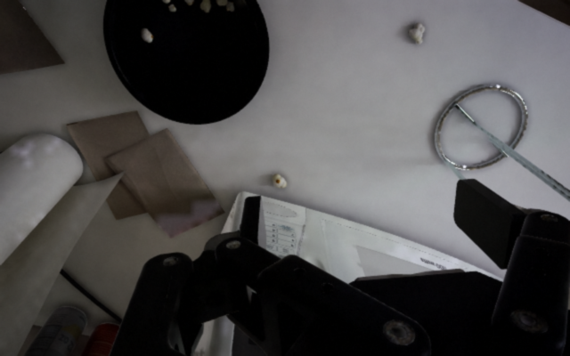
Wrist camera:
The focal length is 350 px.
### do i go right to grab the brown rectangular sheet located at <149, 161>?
No.

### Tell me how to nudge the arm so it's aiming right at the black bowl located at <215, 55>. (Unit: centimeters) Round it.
11 to the left; 5 up

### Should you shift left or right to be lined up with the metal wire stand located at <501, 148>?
right

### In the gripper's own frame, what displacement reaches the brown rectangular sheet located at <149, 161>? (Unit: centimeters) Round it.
22 to the left; 9 down; 34 forward

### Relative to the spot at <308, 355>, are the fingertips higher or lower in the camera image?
Higher.

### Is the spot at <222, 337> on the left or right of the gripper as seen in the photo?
left

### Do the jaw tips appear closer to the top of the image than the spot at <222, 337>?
Yes.

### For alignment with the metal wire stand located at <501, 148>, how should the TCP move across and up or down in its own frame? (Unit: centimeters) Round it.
27 to the right; 7 down

